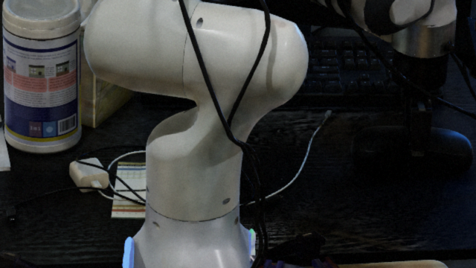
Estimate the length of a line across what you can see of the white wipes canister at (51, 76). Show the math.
True span ≈ 10.5 cm
Endpoints: (3, 77), (81, 76)
Apparent span = √((81 − 3)² + (77 − 76)²) = 78 px
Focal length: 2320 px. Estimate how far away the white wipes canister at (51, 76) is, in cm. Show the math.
Distance from the camera = focal length × true span ÷ apparent span = 2320 × 10.5 ÷ 78 = 312.3 cm
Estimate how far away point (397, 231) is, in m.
3.074
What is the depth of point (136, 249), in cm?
272.2
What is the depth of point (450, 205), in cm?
313.9
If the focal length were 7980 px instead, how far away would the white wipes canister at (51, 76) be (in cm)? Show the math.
Distance from the camera = focal length × true span ÷ apparent span = 7980 × 10.5 ÷ 78 = 1074.2 cm
